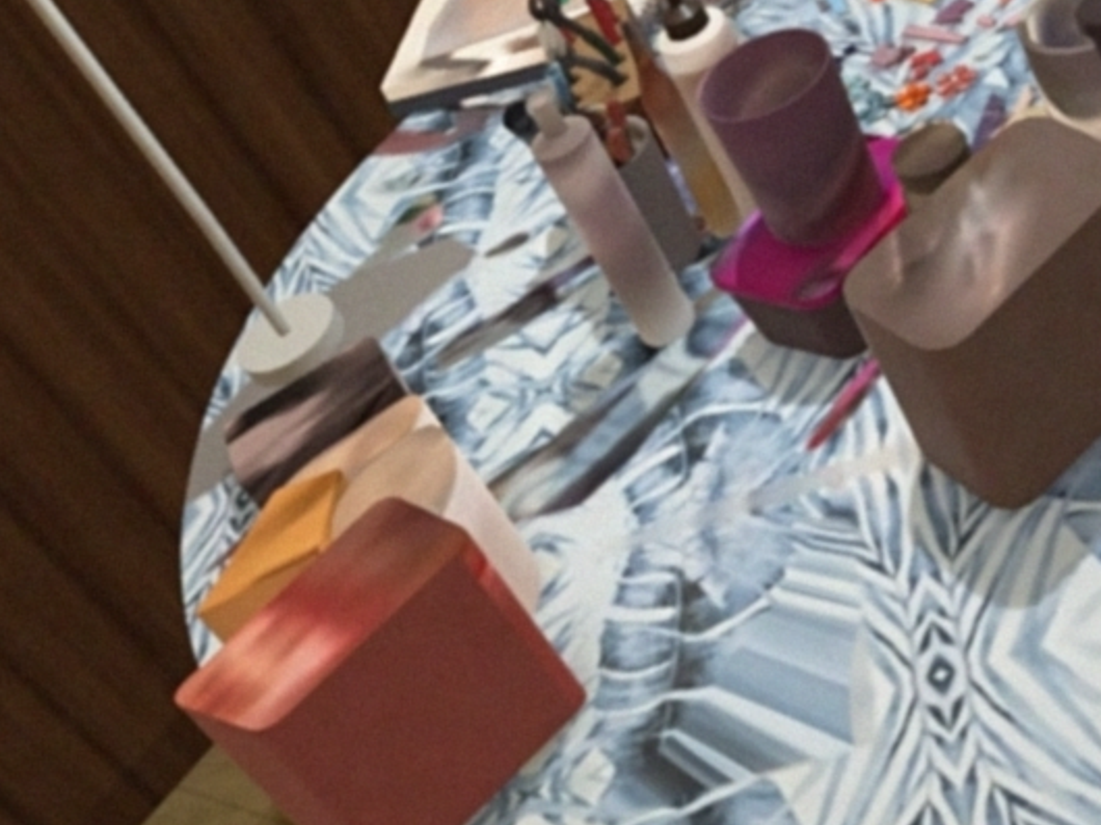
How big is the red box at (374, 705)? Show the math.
Real size ≈ 21.0 cm
Edges: (274, 803), (503, 580)
Size in pixels = √((503 − 274)² + (803 − 580)²) = 320 px
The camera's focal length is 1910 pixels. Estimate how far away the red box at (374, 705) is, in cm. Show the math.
Depth = focal length × real size / size in pixels = 1910 × 21.0 / 320 = 125.3 cm
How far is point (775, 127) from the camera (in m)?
1.297
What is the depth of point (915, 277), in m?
1.193
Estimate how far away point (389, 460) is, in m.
1.321
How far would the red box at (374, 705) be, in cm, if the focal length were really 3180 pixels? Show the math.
Depth = focal length × real size / size in pixels = 3180 × 21.0 / 320 = 208.7 cm
